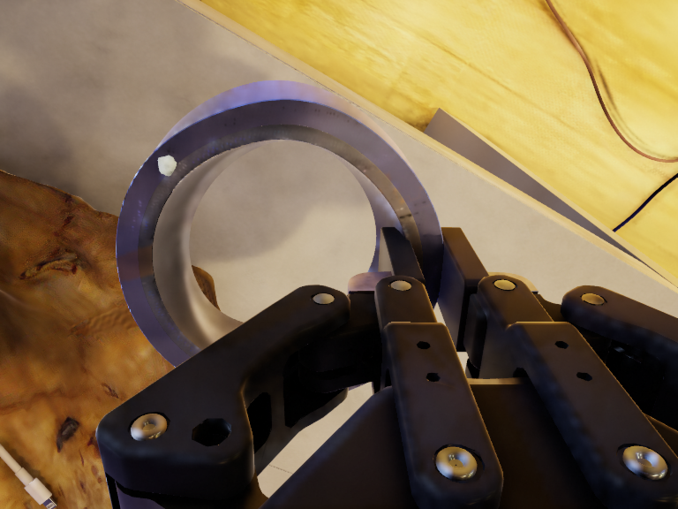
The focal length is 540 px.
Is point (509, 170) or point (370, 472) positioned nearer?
point (370, 472)

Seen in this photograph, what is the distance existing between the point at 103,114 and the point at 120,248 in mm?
128

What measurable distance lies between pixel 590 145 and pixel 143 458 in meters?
1.131

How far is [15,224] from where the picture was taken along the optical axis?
23.6 centimetres

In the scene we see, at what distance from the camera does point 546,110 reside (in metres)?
1.023

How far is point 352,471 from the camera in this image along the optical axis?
78 mm

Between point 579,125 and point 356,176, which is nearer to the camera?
point 356,176

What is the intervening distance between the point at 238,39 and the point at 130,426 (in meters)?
0.203

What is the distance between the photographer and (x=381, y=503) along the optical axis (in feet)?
0.241

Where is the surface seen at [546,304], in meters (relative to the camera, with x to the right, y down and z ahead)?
(0.049, 0.012, 0.129)

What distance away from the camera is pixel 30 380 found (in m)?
0.293

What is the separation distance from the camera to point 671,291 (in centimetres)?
31.2

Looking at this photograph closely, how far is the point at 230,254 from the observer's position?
288mm

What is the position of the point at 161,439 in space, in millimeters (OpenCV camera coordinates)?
(-26, 27, 80)

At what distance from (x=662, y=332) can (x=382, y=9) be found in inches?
36.78

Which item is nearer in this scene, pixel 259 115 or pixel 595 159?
pixel 259 115

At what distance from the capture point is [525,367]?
0.322ft
